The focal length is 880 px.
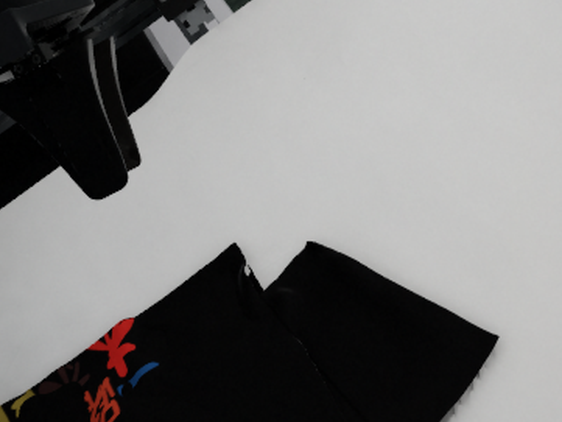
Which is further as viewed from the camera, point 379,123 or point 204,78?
point 204,78

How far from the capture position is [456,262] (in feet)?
2.13

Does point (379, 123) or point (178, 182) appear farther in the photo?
point (178, 182)

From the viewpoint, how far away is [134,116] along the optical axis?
0.87m

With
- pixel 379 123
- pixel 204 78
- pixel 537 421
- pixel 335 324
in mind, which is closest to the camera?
pixel 537 421

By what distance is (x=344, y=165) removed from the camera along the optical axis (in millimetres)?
735

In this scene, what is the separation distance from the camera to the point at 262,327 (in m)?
0.68

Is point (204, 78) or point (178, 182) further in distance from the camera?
point (204, 78)

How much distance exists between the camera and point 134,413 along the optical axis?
674 mm

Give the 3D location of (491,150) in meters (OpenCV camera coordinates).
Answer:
(0.159, -0.046, 0.689)

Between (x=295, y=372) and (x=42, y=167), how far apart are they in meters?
0.76

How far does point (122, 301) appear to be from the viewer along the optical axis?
751mm

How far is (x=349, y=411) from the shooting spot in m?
0.61

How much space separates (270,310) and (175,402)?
0.10 meters

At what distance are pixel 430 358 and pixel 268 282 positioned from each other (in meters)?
0.15

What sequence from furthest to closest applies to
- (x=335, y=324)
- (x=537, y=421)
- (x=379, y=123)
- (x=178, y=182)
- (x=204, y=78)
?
(x=204, y=78)
(x=178, y=182)
(x=379, y=123)
(x=335, y=324)
(x=537, y=421)

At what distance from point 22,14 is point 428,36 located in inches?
18.32

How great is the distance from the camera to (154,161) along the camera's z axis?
0.82m

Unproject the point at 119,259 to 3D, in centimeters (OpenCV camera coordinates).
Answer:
(-14.4, 4.3, 77.7)

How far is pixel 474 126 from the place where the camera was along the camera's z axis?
2.316 feet

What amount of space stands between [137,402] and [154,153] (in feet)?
0.83

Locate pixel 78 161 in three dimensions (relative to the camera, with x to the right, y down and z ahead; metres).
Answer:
(-0.097, -0.024, 0.420)

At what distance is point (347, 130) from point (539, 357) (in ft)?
0.84
